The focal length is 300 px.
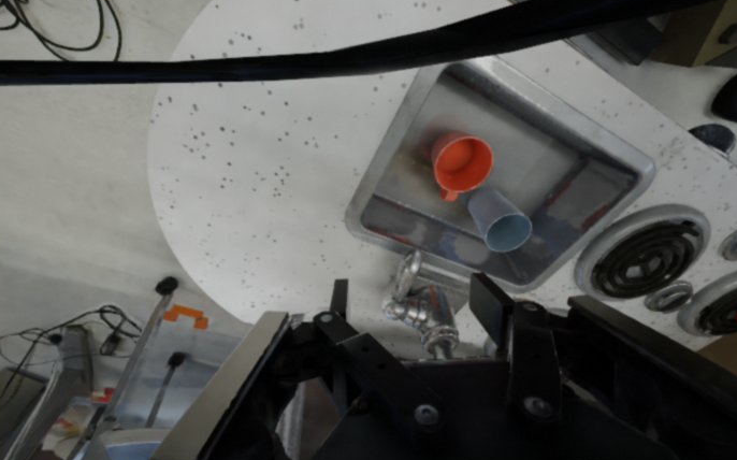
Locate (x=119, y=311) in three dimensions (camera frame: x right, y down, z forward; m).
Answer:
(-0.931, 0.305, 1.128)

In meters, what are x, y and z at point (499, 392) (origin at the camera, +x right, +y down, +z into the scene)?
(0.034, 0.042, 0.078)

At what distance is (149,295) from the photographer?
1090 mm

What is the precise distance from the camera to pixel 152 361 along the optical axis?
4.328 feet

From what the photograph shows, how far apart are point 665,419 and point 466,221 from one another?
0.314 metres

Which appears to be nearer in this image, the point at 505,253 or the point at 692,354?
the point at 692,354

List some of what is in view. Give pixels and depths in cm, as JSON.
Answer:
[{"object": "grey cup", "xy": [502, 233], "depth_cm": 34.2}, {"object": "red cup", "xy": [457, 152], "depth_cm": 32.1}, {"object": "faucet handle", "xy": [398, 307], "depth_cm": 28.8}]

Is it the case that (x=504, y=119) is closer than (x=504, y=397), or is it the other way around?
(x=504, y=397)

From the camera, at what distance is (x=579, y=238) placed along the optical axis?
31.7cm

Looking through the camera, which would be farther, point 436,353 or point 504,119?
point 504,119

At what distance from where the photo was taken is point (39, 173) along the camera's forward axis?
81.2 cm

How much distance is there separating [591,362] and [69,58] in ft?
3.348

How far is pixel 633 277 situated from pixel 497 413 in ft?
1.253

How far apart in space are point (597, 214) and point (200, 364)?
1573mm

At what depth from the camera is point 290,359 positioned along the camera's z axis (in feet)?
0.356

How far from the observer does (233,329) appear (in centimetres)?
122.7

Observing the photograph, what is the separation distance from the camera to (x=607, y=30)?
2.174 ft

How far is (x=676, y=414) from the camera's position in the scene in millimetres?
72
